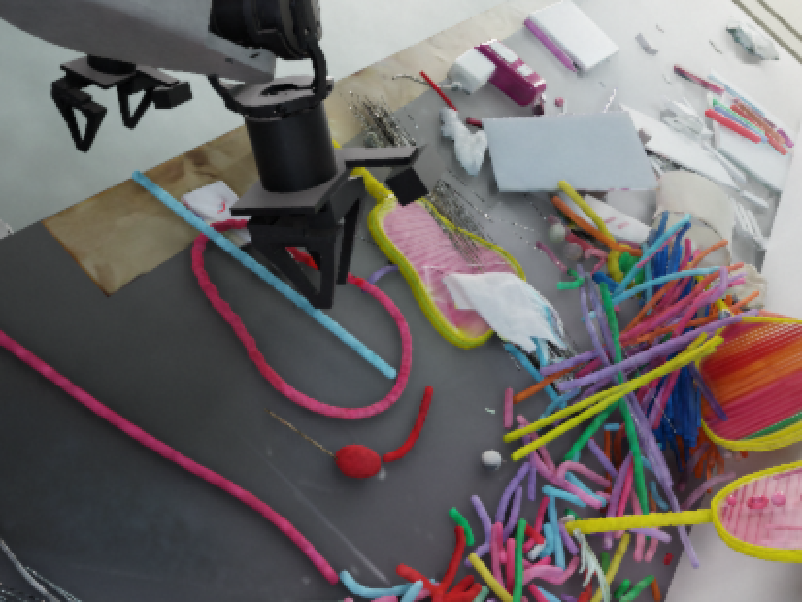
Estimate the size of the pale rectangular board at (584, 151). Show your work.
Actual size ≈ 18.1 cm
Edge pixels: (489, 154), (644, 150)
Size in the image = sqrt((644 - 489)^2 + (154 - 150)^2) = 155 px
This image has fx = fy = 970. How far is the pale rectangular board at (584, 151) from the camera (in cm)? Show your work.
Distance = focal length * actual size / size in the image = 970 * 18.1 / 155 = 113.3 cm
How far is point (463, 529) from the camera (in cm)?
72.1
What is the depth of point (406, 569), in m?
0.657
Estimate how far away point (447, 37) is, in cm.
124.4
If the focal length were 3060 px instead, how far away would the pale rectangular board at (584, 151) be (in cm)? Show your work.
Distance = focal length * actual size / size in the image = 3060 * 18.1 / 155 = 357.3 cm
